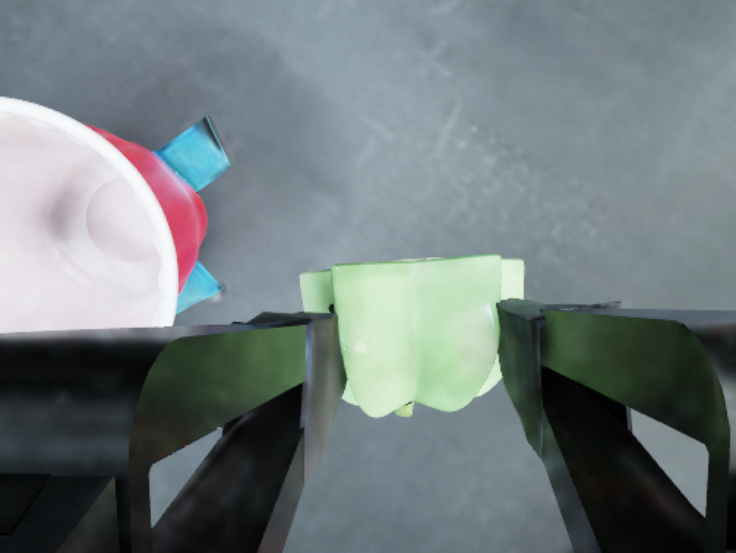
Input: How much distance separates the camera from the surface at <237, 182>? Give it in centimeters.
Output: 28.0 cm
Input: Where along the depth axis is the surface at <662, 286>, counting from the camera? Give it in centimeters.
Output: 29.0 cm
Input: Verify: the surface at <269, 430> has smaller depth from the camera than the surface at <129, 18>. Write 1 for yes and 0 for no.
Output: 1
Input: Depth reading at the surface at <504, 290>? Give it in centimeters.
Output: 13.1 cm
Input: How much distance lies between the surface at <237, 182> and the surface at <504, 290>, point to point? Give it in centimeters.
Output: 17.9 cm
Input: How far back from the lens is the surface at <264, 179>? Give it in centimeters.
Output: 28.0 cm
